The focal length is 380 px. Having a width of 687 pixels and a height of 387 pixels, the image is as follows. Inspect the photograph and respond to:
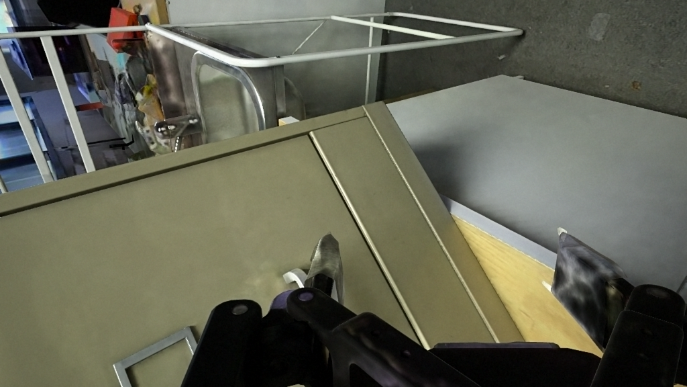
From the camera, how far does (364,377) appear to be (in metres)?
0.10

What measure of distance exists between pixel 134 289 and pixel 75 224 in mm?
67

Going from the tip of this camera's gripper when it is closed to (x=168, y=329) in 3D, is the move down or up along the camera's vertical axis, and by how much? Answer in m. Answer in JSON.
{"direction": "down", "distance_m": 0.079}

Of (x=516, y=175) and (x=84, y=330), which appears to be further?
(x=516, y=175)

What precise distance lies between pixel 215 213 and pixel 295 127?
130 mm

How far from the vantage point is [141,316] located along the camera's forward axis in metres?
0.29

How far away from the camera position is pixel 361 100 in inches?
68.22

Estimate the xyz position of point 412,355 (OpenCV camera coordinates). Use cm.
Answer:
(1.5, 3.4, 8.2)

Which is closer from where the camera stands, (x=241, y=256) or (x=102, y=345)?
(x=102, y=345)

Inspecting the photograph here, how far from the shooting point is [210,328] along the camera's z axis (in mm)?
100

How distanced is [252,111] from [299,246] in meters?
0.84

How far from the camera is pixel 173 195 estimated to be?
0.33 metres

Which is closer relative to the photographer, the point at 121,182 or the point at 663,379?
the point at 663,379

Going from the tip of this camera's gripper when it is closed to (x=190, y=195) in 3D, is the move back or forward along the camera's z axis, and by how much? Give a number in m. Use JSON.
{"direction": "forward", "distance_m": 0.170}

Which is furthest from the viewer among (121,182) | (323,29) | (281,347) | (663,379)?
(323,29)

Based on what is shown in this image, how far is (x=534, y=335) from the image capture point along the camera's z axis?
42.7 cm

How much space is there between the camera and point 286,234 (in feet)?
1.20

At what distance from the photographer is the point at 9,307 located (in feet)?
0.84

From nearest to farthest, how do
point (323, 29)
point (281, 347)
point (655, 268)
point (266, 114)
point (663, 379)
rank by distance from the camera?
1. point (663, 379)
2. point (281, 347)
3. point (655, 268)
4. point (266, 114)
5. point (323, 29)

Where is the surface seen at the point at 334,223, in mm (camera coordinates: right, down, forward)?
(-9, 31, 393)

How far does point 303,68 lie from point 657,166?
3.754ft

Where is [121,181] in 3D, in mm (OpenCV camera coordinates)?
(-183, -10, 315)

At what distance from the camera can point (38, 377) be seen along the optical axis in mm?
248

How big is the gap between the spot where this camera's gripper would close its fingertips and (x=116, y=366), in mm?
242

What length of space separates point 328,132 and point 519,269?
257 millimetres

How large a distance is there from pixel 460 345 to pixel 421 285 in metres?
0.32

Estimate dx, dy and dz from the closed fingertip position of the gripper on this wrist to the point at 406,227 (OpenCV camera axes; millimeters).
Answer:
(28, 13, 259)
